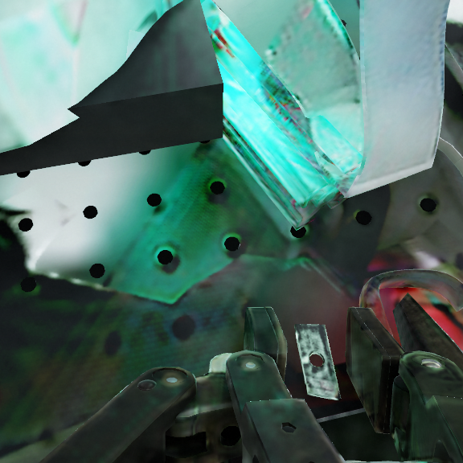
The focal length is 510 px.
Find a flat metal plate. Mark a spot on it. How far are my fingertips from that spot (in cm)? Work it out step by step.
Where the fingertips would meet: at (303, 333), depth: about 16.8 cm
Flat metal plate: at (317, 382), depth: about 16.2 cm
Ahead = object depth - fingertip depth = 16.2 - 16.8 = -0.6 cm
Right of the fingertips: about 0.3 cm
Down from the fingertips: about 1.4 cm
Distance = sqrt(ahead^2 + right^2 + down^2) = sqrt((-0.6)^2 + 0.3^2 + 1.4^2) = 1.6 cm
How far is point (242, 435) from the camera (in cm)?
9.8
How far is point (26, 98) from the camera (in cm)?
15.2
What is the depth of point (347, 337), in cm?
16.5
